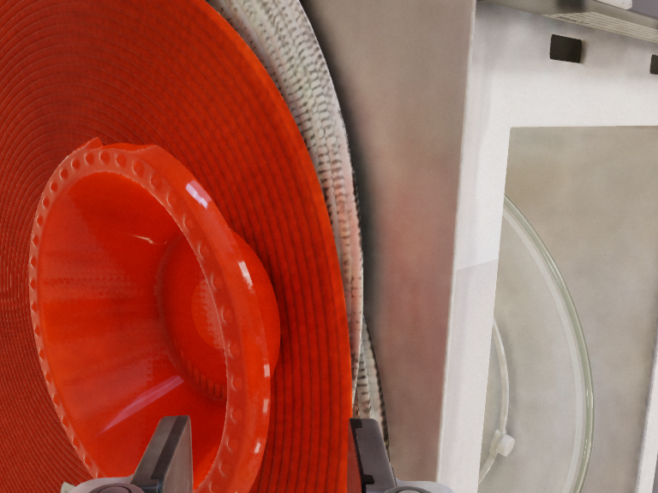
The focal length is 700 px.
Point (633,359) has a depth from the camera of 44.4 centimetres.
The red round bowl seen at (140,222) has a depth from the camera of 29.2 centimetres.
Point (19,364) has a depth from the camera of 42.8 centimetres.
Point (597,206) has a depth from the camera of 44.6 centimetres.
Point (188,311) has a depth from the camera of 30.3 centimetres.
